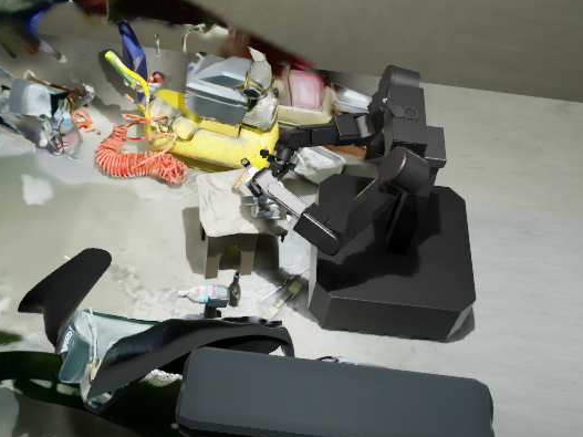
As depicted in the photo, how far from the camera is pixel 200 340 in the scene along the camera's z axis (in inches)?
92.42

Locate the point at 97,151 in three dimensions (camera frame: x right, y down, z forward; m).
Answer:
(-0.834, -0.291, 3.448)

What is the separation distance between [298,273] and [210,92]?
2.649 feet

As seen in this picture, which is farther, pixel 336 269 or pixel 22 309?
pixel 336 269

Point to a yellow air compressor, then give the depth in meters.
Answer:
(241, 107), 3.164 meters

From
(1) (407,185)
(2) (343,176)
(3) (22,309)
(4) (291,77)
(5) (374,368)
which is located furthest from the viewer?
(4) (291,77)

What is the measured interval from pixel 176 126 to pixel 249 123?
12.37 inches

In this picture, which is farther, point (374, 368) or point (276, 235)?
point (276, 235)

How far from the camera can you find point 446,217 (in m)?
3.257

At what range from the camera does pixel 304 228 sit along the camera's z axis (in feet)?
8.894

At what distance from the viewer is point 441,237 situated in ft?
10.467

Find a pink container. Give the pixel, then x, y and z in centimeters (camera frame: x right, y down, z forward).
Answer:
(308, 94), at (7.4, -55.6, 361.7)

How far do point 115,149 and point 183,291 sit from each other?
0.891 m

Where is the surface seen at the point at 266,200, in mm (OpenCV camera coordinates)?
(-94, -65, 2969)

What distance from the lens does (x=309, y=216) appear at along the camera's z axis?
2.694 metres

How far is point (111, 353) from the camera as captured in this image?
230.7 centimetres

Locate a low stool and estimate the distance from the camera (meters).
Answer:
(210, 264), 3.137 meters

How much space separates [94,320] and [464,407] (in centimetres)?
123.5

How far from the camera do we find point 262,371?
7.374 feet

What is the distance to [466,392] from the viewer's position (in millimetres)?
2247
